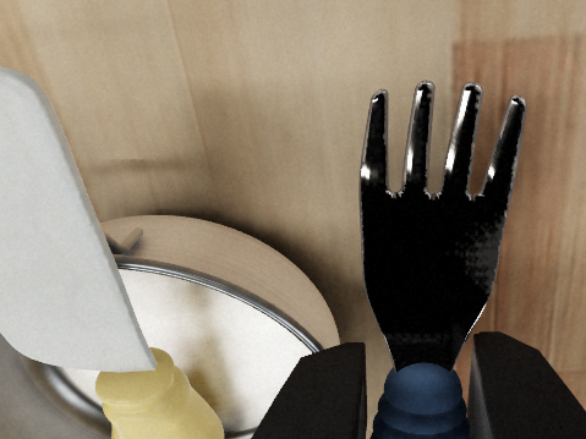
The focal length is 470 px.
Find the depth of the spot at (81, 349). Answer in inches. Round it. -> 4
Tell me how far into the scene the spot at (390, 395) sits, measured from the camera. Answer in inches. Round it. -> 3
Which is closest to the camera between the spot at (357, 393) and the spot at (187, 431)? -> spot at (357, 393)
camera to the spot at (428, 335) distance pls
Answer in inches. Round it. -> 3
